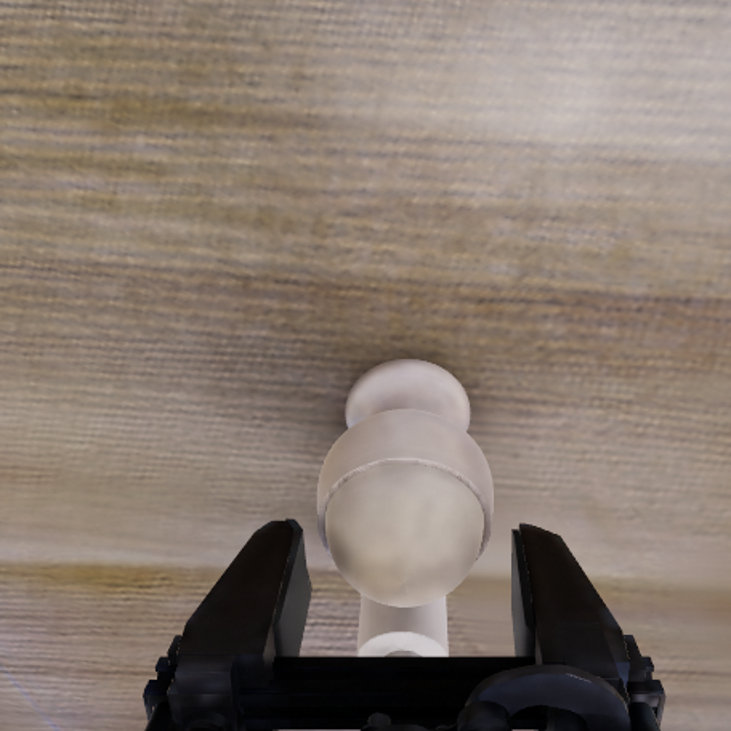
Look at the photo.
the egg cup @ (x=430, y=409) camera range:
0.215 metres
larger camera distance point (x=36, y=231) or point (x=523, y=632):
point (x=36, y=231)
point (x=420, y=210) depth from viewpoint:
0.196 metres
